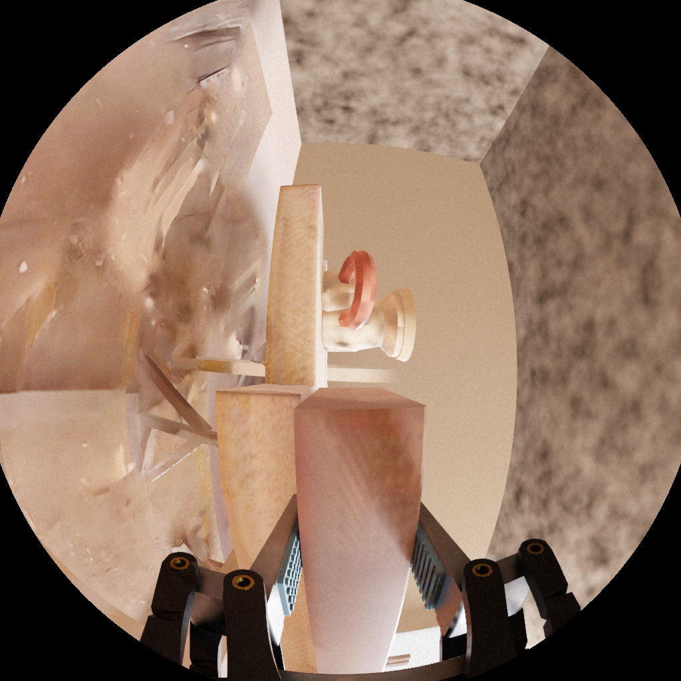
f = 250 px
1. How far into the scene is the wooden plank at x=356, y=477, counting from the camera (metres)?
0.076 meters
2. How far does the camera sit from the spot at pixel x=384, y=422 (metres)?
0.078 meters
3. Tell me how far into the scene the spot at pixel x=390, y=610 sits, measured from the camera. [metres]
0.066 meters
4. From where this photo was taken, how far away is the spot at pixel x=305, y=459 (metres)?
0.077 meters
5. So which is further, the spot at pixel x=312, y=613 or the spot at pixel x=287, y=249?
the spot at pixel x=287, y=249
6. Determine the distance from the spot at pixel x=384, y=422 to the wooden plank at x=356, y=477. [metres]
0.022 meters
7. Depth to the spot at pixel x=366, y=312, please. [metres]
0.238 meters
